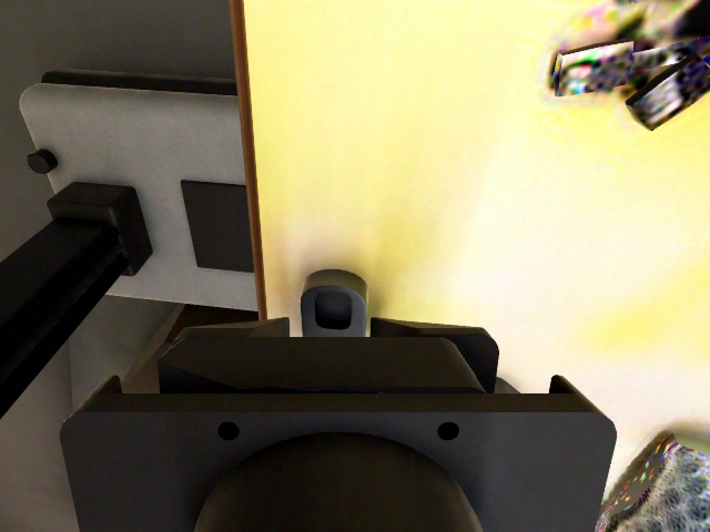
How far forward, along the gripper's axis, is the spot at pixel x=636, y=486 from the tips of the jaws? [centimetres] 1.5 centimetres more.
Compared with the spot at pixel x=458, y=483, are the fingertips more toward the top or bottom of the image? The fingertips are nearer the top of the image than the spot at pixel x=458, y=483.
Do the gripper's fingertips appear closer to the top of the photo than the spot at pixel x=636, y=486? Yes.
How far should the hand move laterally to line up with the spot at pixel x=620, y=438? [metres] Just about 0.151 metres to the right.
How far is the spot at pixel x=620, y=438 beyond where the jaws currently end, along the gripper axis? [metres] 0.013 metres more.
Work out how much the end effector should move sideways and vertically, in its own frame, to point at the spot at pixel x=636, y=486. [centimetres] Shift 16.7 centimetres to the right and 9.9 centimetres down.
